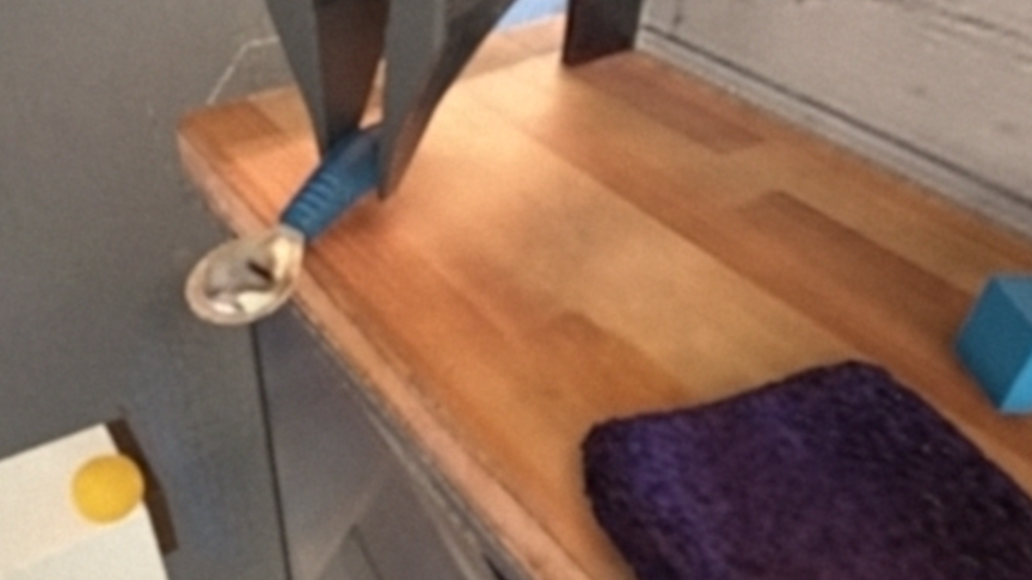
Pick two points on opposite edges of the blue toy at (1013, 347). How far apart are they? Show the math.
Real span: about 4.1 cm
Endpoints: (1013, 275), (1013, 411)
Span in pixels = 411 - 275 = 136 px
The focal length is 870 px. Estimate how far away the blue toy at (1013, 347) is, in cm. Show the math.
Distance from the camera = focal length * real span / span in pixels = 870 * 4.1 / 136 = 26.2 cm
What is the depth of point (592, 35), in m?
0.455
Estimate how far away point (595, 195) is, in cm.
36.3
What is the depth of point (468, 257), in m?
0.329
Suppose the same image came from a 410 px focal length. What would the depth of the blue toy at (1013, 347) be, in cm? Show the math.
Distance from the camera = focal length * real span / span in pixels = 410 * 4.1 / 136 = 12.4 cm
